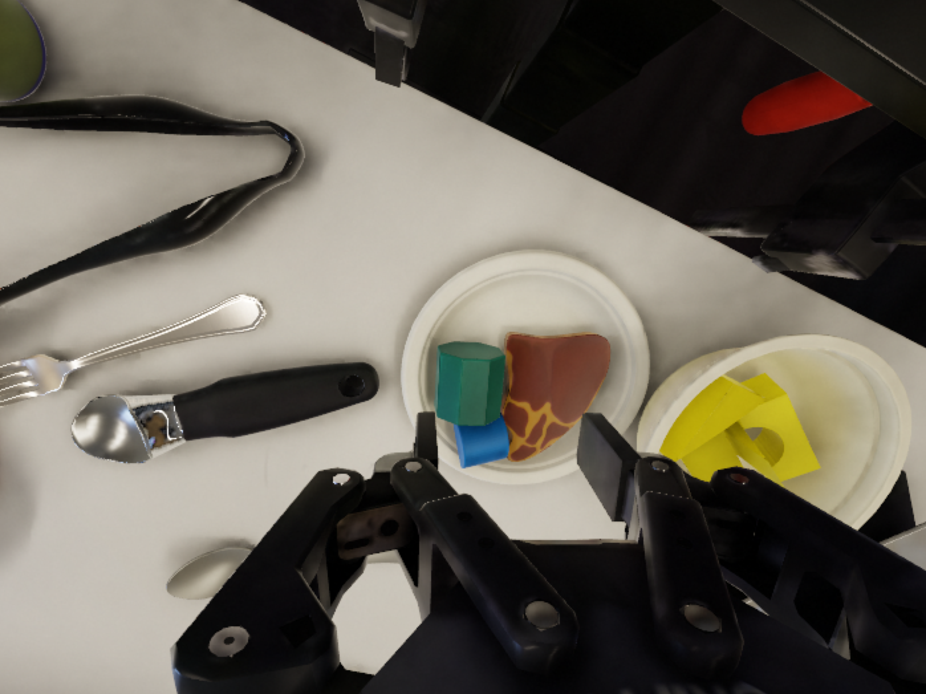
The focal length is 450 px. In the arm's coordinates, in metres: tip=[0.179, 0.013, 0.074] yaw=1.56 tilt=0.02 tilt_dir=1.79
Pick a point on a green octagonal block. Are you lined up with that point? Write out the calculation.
Green octagonal block: pixel (467, 365)
Going straight down, the gripper lands at: (478, 367)
Error right in the image: about -0.006 m
Error up in the image: about 0.002 m
Image right, in the arm's axes = (cos(yaw), sin(yaw)) = (cos(1.56), sin(1.56)) = (0.011, 1.000)
Image up, in the arm's axes = (-sin(yaw), cos(yaw)) = (-1.000, 0.011)
Move = error right * image right + error up * image up = -0.006 * (0.011, 1.000) + 0.002 * (-1.000, 0.011) = (-0.002, -0.006) m
New position = tip + move = (0.179, 0.013) + (-0.002, -0.006) = (0.177, 0.007) m
Length of the move = sqrt((-0.002)^2 + (-0.006)^2) = 0.006 m
Lined up (within 0.02 m)? 0.006 < 0.02, so yes
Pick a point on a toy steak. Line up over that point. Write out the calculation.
Toy steak: pixel (543, 404)
Going straight down, the gripper lands at: (478, 367)
Error right in the image: about 0.045 m
Error up in the image: about -0.031 m
Image right, in the arm's axes = (cos(yaw), sin(yaw)) = (cos(1.56), sin(1.56)) = (0.011, 1.000)
Image up, in the arm's axes = (-sin(yaw), cos(yaw)) = (-1.000, 0.011)
Move = error right * image right + error up * image up = 0.045 * (0.011, 1.000) + (-0.031) * (-1.000, 0.011) = (0.031, 0.045) m
New position = tip + move = (0.179, 0.013) + (0.031, 0.045) = (0.210, 0.058) m
Length of the move = sqrt(0.031^2 + 0.045^2) = 0.055 m
Lined up to begin with (within 0.02 m)? 0.055 >= 0.02, so no
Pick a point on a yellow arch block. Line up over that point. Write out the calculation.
Yellow arch block: pixel (791, 455)
Going straight down, the gripper lands at: (478, 367)
Error right in the image: about 0.198 m
Error up in the image: about -0.058 m
Image right, in the arm's axes = (cos(yaw), sin(yaw)) = (cos(1.56), sin(1.56)) = (0.011, 1.000)
Image up, in the arm's axes = (-sin(yaw), cos(yaw)) = (-1.000, 0.011)
Move = error right * image right + error up * image up = 0.198 * (0.011, 1.000) + (-0.058) * (-1.000, 0.011) = (0.060, 0.197) m
New position = tip + move = (0.179, 0.013) + (0.060, 0.197) = (0.239, 0.210) m
Length of the move = sqrt(0.060^2 + 0.197^2) = 0.206 m
Lined up to begin with (within 0.02 m)? 0.206 >= 0.02, so no
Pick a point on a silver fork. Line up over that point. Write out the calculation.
Silver fork: pixel (47, 377)
Going straight down, the gripper lands at: (478, 367)
Error right in the image: about -0.250 m
Error up in the image: about -0.018 m
Image right, in the arm's axes = (cos(yaw), sin(yaw)) = (cos(1.56), sin(1.56)) = (0.011, 1.000)
Image up, in the arm's axes = (-sin(yaw), cos(yaw)) = (-1.000, 0.011)
Move = error right * image right + error up * image up = -0.250 * (0.011, 1.000) + (-0.018) * (-1.000, 0.011) = (0.015, -0.250) m
New position = tip + move = (0.179, 0.013) + (0.015, -0.250) = (0.194, -0.237) m
Length of the move = sqrt(0.015^2 + (-0.250)^2) = 0.250 m
Lined up to begin with (within 0.02 m)? 0.250 >= 0.02, so no
